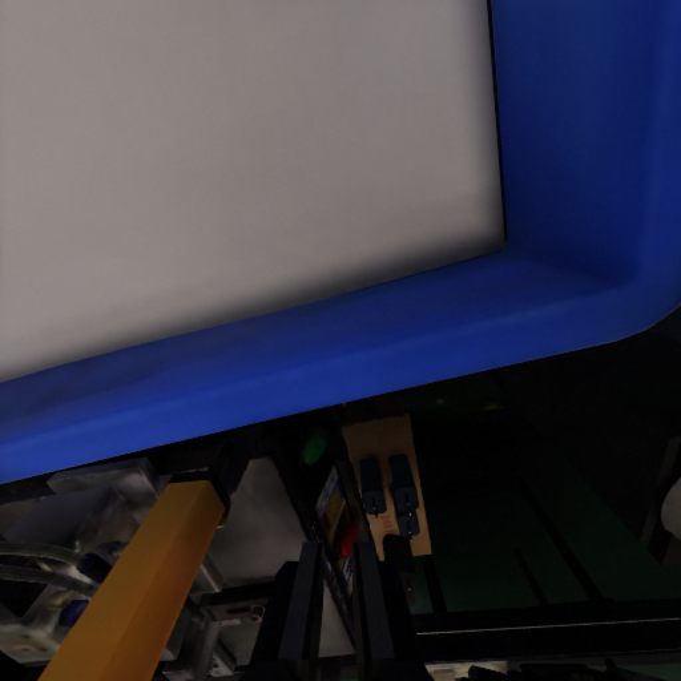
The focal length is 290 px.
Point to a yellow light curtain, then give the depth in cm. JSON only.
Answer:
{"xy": [127, 595], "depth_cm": 13.5}

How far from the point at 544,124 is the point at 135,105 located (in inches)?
7.04

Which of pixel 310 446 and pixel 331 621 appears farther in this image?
pixel 331 621

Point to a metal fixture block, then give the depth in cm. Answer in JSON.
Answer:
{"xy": [136, 475], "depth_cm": 24.8}

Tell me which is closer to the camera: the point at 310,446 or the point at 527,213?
the point at 527,213

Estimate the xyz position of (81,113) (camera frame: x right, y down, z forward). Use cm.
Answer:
(-12.5, -11.0, 14.1)

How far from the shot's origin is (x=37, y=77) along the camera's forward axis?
0.446ft

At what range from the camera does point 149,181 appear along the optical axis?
0.151 m

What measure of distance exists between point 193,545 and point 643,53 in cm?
26.1

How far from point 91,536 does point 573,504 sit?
75.00 inches

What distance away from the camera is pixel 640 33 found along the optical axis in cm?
6.9

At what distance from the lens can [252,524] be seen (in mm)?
288

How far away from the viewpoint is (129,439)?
0.379 ft

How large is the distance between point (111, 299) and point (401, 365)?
182mm

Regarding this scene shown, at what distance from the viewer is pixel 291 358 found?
0.109 m

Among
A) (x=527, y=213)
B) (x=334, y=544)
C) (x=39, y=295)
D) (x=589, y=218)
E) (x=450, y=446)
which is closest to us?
(x=589, y=218)

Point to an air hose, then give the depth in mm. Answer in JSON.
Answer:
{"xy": [12, 572], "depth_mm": 180}

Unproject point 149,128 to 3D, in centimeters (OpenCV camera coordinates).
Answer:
(-9.3, -10.3, 14.2)

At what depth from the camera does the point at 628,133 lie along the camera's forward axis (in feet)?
0.255

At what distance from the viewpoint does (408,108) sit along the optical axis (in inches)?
5.29
